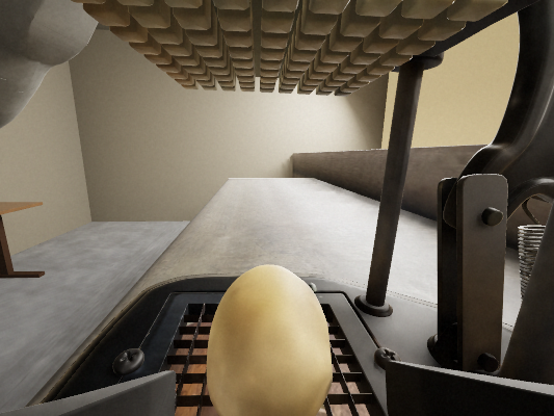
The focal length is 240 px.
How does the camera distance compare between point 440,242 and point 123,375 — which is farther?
point 440,242

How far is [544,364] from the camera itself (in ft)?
0.23

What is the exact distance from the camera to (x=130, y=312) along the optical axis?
0.476 feet

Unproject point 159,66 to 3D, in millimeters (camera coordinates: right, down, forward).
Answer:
(-47, -56, 93)

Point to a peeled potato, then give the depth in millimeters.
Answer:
[261, 351], 72 millimeters

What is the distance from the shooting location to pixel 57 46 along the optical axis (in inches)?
13.57

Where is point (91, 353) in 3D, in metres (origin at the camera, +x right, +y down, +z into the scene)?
(-0.092, 0.072, 0.115)

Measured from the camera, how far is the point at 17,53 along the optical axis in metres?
0.32

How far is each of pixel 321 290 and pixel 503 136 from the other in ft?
0.43

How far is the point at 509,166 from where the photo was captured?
0.11m

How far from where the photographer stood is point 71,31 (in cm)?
34.2

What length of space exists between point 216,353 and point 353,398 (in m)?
0.07

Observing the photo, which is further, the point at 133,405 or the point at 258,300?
the point at 258,300

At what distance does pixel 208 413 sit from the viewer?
8.19 inches

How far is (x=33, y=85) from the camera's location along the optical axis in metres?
0.37

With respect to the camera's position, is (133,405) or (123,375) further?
(123,375)

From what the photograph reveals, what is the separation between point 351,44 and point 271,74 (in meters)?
0.04

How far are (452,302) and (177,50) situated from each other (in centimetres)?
16.3
